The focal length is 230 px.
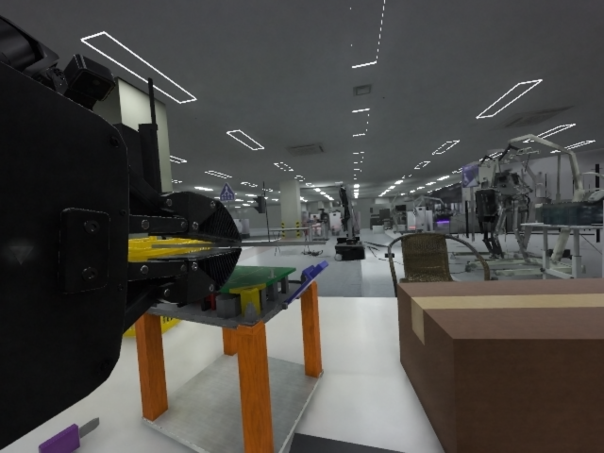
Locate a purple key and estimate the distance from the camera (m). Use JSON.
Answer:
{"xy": [73, 436], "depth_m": 0.235}

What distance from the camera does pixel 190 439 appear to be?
23.4 centimetres

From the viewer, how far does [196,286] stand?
13.5 cm

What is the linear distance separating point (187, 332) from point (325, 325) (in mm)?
289

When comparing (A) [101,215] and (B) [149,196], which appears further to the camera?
(B) [149,196]

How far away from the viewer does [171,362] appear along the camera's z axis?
37.9 centimetres

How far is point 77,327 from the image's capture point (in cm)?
6.0

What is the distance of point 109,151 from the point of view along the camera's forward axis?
0.231ft

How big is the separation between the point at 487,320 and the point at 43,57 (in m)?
0.76

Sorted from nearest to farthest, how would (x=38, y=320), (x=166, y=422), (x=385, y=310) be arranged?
(x=38, y=320)
(x=166, y=422)
(x=385, y=310)

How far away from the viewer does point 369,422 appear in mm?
249

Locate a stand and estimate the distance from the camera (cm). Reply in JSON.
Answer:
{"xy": [278, 394], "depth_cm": 28.7}

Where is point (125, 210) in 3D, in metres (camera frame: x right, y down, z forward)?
(-0.057, -0.005, 0.074)

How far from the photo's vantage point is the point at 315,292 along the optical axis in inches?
12.48

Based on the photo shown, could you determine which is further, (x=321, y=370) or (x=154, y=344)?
(x=321, y=370)

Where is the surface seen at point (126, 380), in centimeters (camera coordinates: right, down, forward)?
(-26.0, 22.9, 34.1)

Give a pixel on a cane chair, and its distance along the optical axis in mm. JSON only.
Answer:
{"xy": [432, 246], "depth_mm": 1733}

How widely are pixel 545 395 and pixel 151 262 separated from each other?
293mm

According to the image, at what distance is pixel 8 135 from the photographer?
4.8cm

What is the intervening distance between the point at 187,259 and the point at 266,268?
0.19 m
